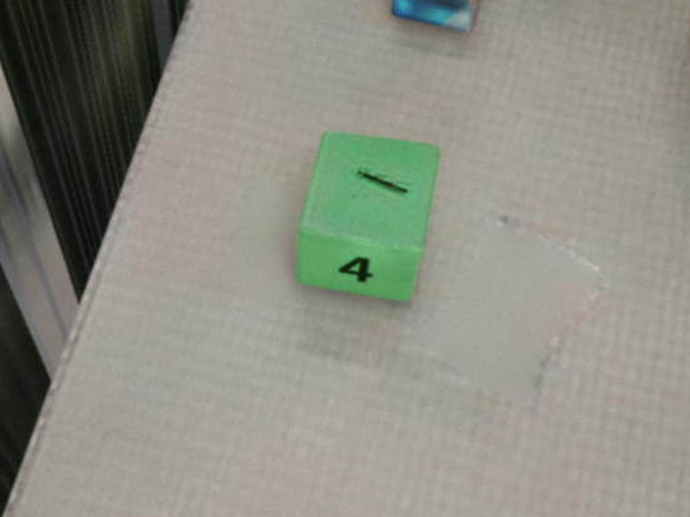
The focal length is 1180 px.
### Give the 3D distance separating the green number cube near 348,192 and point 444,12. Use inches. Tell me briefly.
Just about 7.9 in.

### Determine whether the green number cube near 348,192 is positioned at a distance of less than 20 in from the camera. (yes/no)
No

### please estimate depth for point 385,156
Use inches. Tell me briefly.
Around 27.5 in.

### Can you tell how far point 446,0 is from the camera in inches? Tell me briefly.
Around 31.9 in.

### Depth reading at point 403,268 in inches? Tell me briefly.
Close to 27.3 in.

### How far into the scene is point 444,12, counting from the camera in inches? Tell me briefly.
The depth is 32.3 in.

